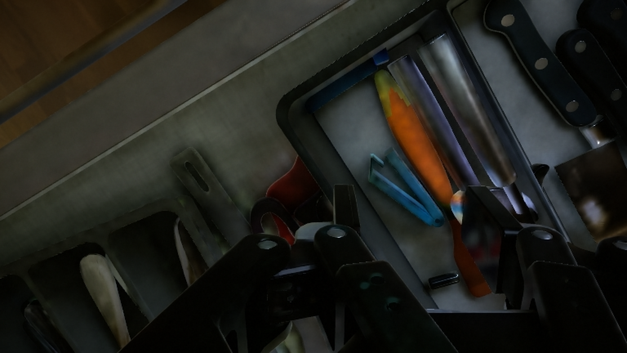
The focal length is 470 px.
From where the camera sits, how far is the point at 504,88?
300 mm

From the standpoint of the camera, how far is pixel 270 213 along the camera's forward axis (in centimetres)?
33.8

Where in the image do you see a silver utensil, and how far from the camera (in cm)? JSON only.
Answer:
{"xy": [493, 158], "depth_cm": 27.6}

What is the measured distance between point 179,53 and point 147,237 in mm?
225

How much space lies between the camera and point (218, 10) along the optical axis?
151mm

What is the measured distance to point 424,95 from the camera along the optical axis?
0.951 feet

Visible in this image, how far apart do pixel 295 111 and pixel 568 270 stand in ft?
0.651

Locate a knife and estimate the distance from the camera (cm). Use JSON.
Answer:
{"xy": [609, 88], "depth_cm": 28.4}

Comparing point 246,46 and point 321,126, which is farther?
point 321,126

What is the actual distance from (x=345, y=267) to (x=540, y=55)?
0.780 ft

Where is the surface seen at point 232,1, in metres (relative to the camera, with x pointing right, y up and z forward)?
(-0.026, 0.056, 0.150)

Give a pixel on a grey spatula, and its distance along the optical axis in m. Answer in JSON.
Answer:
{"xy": [234, 225], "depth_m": 0.339}

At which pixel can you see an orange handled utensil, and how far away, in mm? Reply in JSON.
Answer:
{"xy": [422, 155], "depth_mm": 301}

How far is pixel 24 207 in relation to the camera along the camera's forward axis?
0.350 meters

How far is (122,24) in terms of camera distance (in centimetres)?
23.5

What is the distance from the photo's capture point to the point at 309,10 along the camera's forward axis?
0.491 feet

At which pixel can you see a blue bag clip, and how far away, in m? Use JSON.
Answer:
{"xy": [428, 214], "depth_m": 0.313}

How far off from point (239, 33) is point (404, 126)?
164mm

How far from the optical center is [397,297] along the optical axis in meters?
0.090

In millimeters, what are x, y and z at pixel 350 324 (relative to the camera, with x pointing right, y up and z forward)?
(8, -32, 102)

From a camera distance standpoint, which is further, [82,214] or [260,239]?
[82,214]
